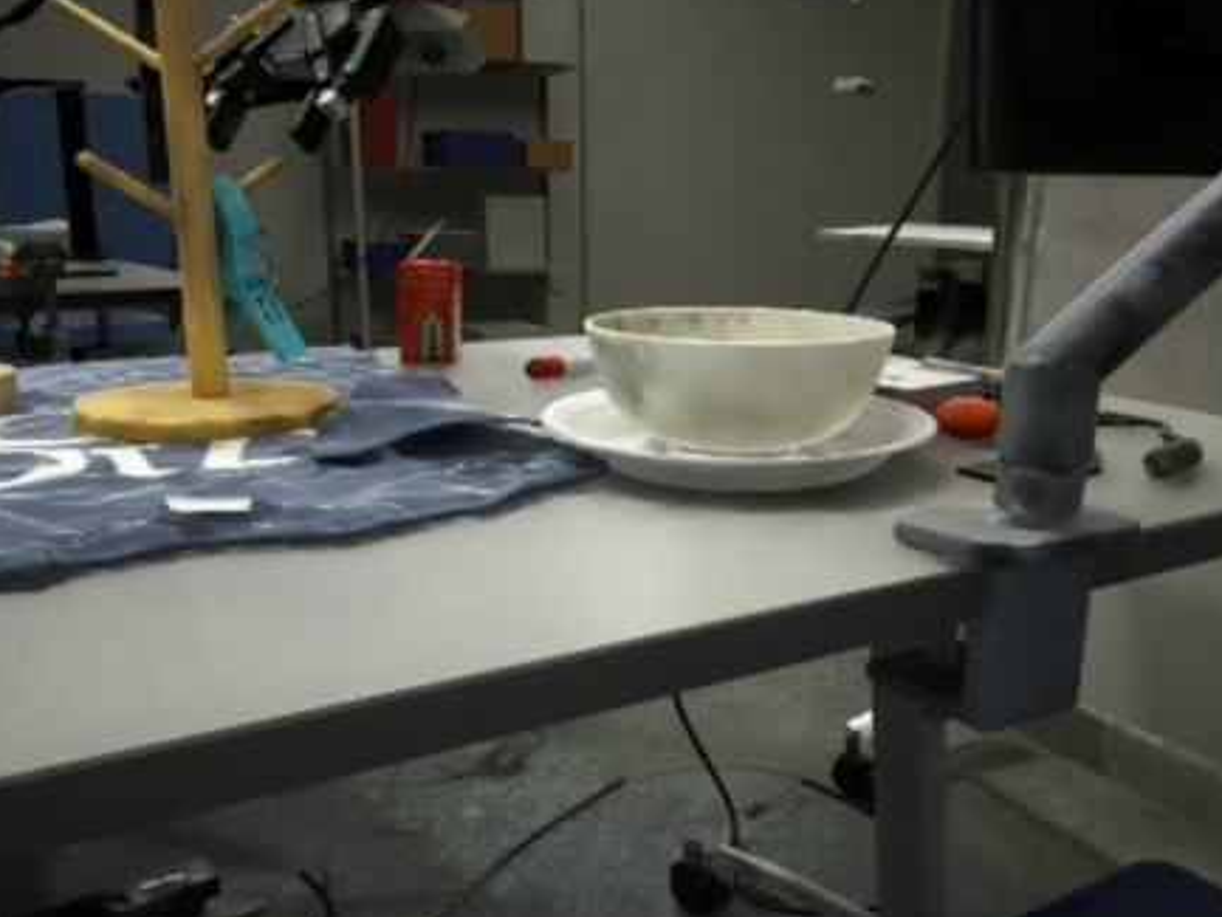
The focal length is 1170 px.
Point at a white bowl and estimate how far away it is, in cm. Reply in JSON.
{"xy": [746, 365], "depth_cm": 59.2}
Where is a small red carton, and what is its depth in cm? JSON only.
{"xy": [436, 294], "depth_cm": 99.5}
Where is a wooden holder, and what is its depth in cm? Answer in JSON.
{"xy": [134, 407], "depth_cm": 71.9}
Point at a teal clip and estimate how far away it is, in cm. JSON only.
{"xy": [244, 252], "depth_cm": 75.6}
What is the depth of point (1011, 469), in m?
0.501
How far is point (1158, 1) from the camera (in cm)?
64.4
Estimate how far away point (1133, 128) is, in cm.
68.5
